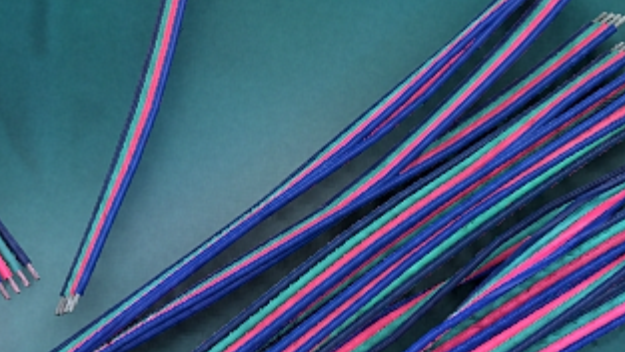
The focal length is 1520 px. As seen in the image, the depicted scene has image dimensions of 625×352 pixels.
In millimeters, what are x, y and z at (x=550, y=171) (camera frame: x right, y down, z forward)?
(32, -1, 213)

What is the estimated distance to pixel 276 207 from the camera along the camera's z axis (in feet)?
0.69

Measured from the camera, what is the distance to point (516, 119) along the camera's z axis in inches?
8.58

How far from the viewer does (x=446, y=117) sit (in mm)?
216

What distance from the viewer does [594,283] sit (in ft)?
0.69

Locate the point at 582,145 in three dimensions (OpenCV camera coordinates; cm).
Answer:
(3.7, -0.4, 21.4)

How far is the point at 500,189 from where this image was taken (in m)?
0.21

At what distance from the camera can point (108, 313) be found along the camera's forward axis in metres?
0.21

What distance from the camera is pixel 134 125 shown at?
8.57 inches

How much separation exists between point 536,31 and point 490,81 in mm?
10

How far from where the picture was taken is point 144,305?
0.670 feet

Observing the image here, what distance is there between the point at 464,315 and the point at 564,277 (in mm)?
18

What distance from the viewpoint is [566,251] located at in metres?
0.21

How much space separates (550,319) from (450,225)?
0.02m

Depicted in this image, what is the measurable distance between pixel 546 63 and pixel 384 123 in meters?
0.03

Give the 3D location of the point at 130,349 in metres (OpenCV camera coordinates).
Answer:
(-0.024, 0.023, 0.202)

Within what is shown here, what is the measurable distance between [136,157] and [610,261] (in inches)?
2.63
